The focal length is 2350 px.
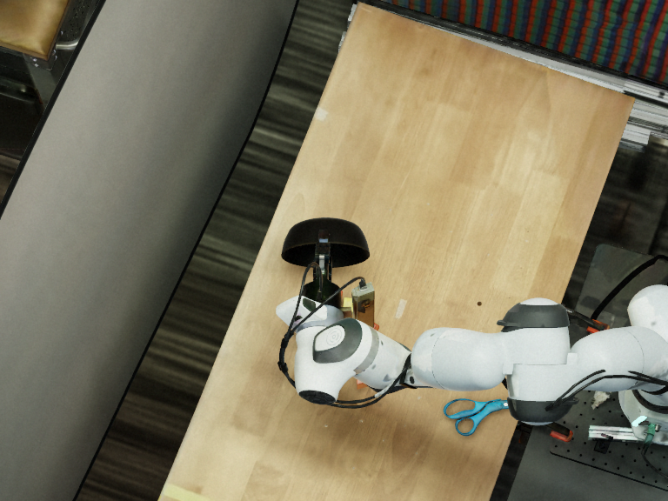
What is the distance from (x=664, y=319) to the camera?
422.2 cm

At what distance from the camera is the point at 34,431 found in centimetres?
474.4

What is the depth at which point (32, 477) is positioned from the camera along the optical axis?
4.875m

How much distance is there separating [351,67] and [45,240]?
0.869 metres

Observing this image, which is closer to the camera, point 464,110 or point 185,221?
point 464,110

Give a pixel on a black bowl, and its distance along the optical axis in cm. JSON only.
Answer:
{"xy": [348, 245], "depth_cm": 463.5}

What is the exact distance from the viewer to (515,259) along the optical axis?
15.480ft

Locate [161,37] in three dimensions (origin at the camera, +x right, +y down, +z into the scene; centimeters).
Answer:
(-33.0, -40.7, 449.9)

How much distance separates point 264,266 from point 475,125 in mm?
522

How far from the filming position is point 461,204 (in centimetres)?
475.4

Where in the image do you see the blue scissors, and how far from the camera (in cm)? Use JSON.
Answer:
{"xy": [478, 407], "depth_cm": 462.0}

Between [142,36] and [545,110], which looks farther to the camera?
[545,110]

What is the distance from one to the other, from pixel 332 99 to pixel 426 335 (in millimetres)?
865

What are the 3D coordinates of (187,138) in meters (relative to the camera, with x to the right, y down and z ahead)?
(-0.312, -0.238, 5.009)

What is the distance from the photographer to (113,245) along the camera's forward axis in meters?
4.767

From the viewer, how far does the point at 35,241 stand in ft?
13.860

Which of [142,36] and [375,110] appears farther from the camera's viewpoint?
[375,110]

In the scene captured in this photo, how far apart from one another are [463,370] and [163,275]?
1410 mm

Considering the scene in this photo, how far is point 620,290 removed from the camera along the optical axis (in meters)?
4.674
